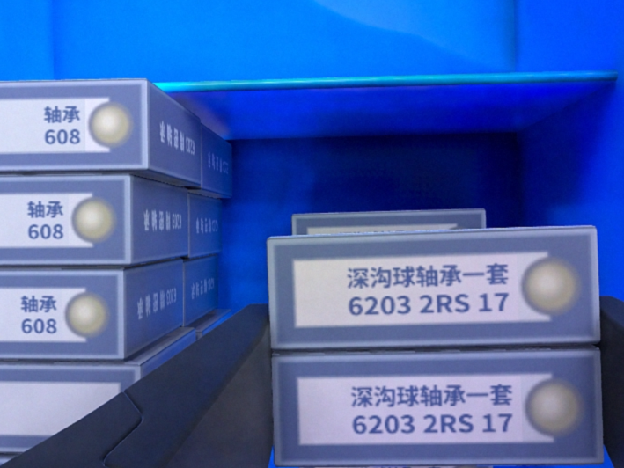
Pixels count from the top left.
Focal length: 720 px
Point x=173, y=64 closer than point x=302, y=427? Return a boolean.
False

Which is closer to the camera if you compare the small grey box @ x=326, y=278 and point x=187, y=254? Answer in a sentence.
Weighing the small grey box @ x=326, y=278 against point x=187, y=254 for camera distance, the nearer is the small grey box @ x=326, y=278.

Estimate how far from the lens point x=150, y=361 is. Answer in a sentence.
The camera sees point x=150, y=361 at a depth of 129 mm.

Check: point x=25, y=338 nearer than 200 mm to camera? Return a boolean.
True

Camera distance of point x=9, y=450? Answer in a sentence.
The depth of point x=9, y=450 is 124 mm.

Point x=187, y=254 and point x=25, y=338: distance? Answer in a sentence.
In the real scene, point x=187, y=254 and point x=25, y=338 are separated by 49 mm, point to point.

